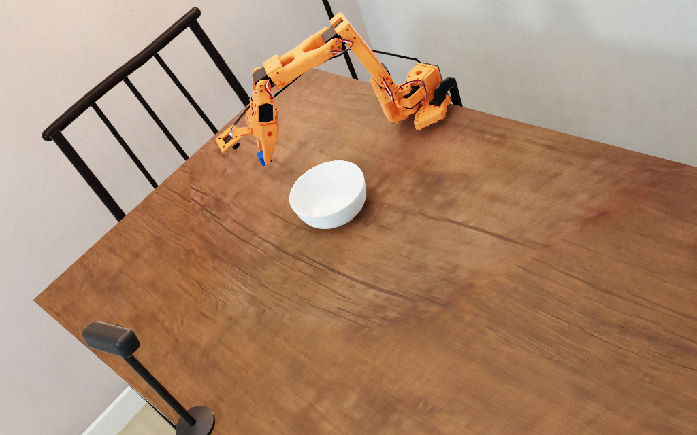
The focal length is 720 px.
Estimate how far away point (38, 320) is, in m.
1.760
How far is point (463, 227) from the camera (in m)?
1.134
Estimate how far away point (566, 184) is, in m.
1.126
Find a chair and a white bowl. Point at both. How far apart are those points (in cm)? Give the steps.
Chair: at (107, 83), depth ≈ 153.7 cm
White bowl: at (342, 182), depth ≈ 127.9 cm
Gap across the image ≈ 55.1 cm
Depth gap = 153.7 − 127.9 = 25.8 cm
Total distance = √(gap across the image² + depth gap²) = √(55.1² + 25.8²) = 60.8 cm
